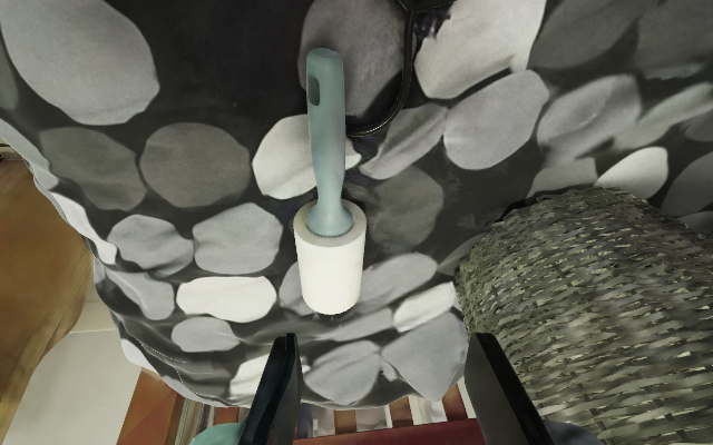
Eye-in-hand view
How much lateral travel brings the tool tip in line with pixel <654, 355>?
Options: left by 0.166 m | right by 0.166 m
right by 0.166 m

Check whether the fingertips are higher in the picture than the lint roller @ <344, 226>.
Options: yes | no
no

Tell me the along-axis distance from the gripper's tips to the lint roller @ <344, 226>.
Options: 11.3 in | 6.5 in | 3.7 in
6.5 in

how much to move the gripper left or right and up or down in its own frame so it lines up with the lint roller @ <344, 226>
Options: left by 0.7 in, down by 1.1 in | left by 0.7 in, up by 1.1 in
left by 0.7 in, down by 1.1 in

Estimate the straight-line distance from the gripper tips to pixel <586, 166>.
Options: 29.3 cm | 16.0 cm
29.3 cm

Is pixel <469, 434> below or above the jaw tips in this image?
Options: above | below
below

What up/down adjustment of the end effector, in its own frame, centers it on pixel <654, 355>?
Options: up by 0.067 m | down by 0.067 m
down by 0.067 m

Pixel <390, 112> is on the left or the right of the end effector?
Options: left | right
right

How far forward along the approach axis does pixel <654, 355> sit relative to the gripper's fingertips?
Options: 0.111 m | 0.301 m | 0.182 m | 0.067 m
0.067 m

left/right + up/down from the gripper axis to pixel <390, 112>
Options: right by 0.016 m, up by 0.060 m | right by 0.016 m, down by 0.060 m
right by 0.016 m, up by 0.060 m

